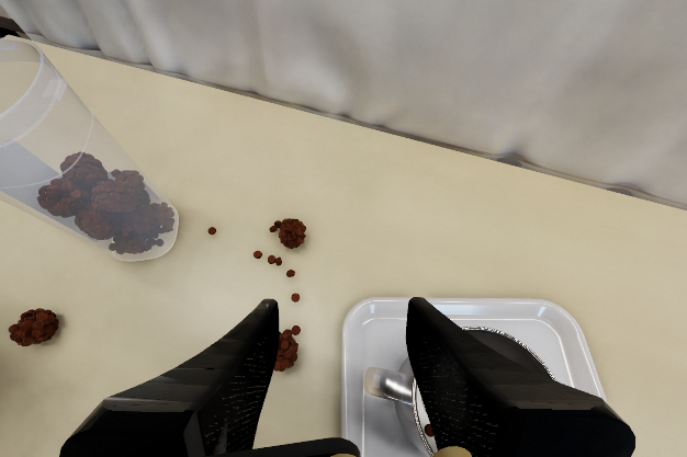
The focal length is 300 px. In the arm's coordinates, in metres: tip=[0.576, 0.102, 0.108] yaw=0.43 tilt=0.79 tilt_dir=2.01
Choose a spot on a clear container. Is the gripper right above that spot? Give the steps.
Clear container: pixel (24, 137)
Where the gripper would land: (342, 347)
Gap right in the picture ≈ -0.164 m
Gap up in the picture ≈ 0.086 m
Picture right, in the arm's axes = (cos(yaw), sin(yaw)) = (cos(0.43), sin(0.43)) = (0.909, 0.417)
Picture up, in the arm's axes = (-sin(yaw), cos(yaw)) = (-0.417, 0.909)
Move = gap right · picture right + gap up · picture up = -0.164 · (0.909, 0.417) + 0.086 · (-0.417, 0.909) = (-0.185, 0.010) m
New position = tip + move = (0.576, 0.102) + (-0.185, 0.010) = (0.391, 0.112) m
Length of the move = √((-0.185)² + 0.010²) = 0.185 m
Lined up (within 0.02 m)? 0.185 ≥ 0.02, so no
